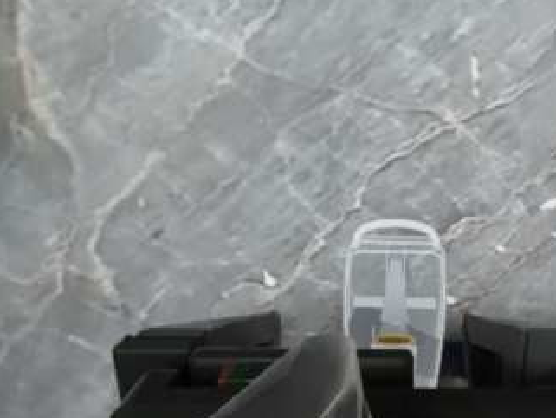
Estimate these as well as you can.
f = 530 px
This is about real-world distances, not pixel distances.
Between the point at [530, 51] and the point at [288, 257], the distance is 12.5 centimeters.
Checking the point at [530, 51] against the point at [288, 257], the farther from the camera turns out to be the point at [288, 257].
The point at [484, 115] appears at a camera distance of 19.2 centimeters.
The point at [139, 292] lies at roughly 25.5 centimeters from the camera.
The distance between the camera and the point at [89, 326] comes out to 26.8 centimeters.
